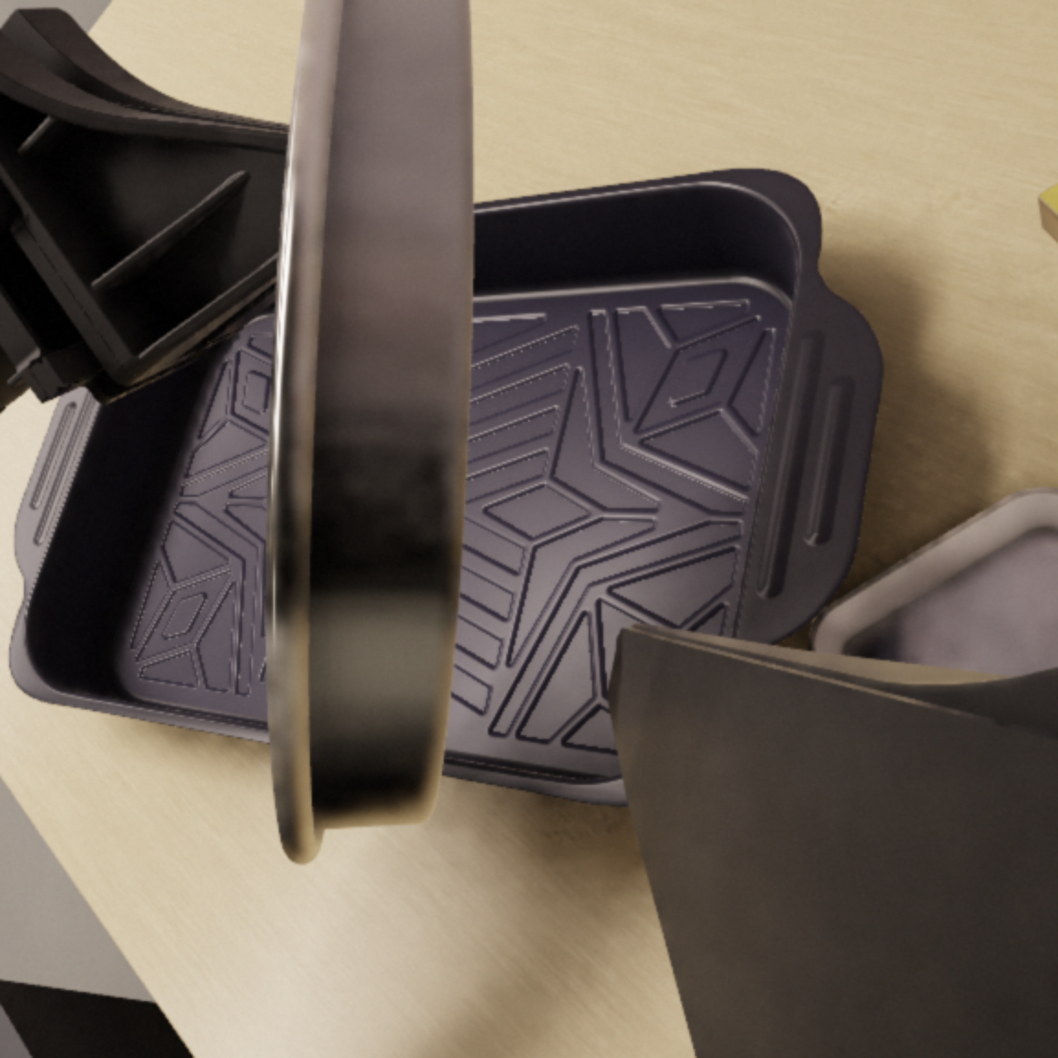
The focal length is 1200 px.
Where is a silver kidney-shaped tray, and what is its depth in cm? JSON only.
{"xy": [356, 132], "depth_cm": 13.2}
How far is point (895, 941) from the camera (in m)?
0.068
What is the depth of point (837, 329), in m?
0.460
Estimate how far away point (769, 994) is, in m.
0.088
